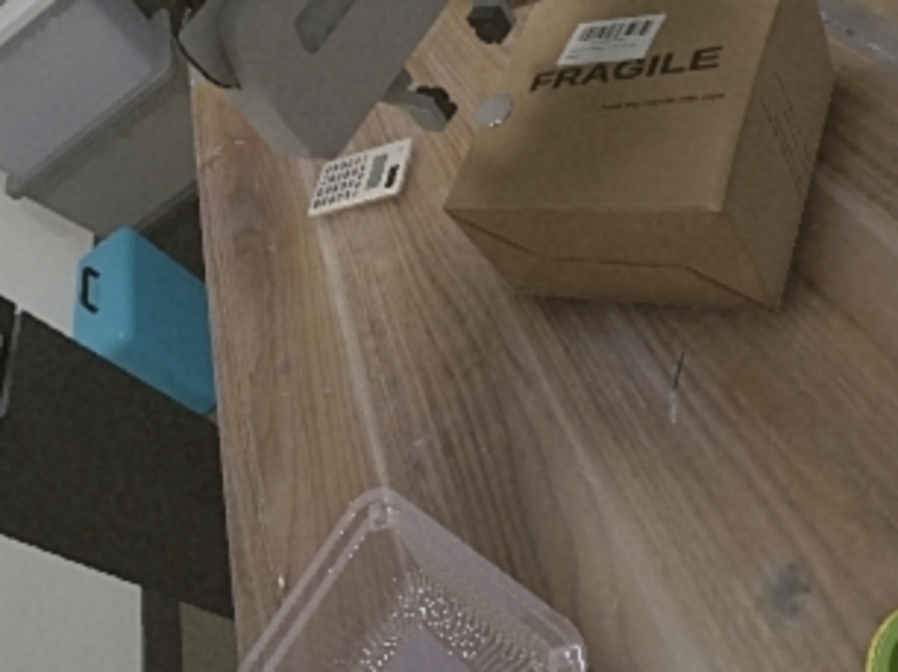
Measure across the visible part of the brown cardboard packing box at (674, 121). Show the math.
Actual span ≈ 15.7 cm
Edges: (513, 109), (821, 133)
Apparent span = √((821 - 513)² + (133 - 109)²) = 309 px
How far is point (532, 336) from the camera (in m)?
0.448
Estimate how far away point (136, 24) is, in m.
1.966
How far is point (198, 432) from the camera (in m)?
0.947
